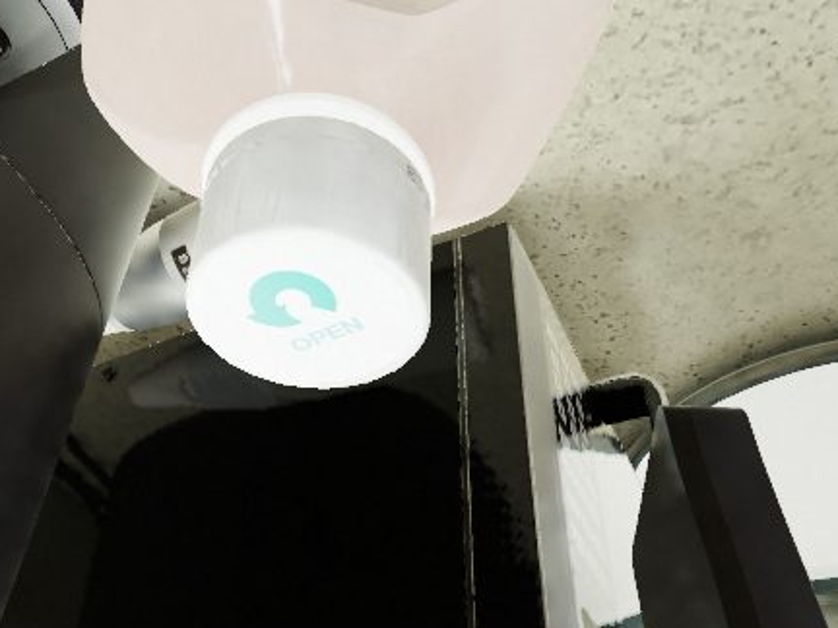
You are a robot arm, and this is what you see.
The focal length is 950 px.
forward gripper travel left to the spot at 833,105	35.5 cm
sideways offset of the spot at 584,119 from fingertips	8.8 cm to the right
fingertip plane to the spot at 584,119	35.5 cm
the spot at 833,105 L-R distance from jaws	20.4 cm to the right
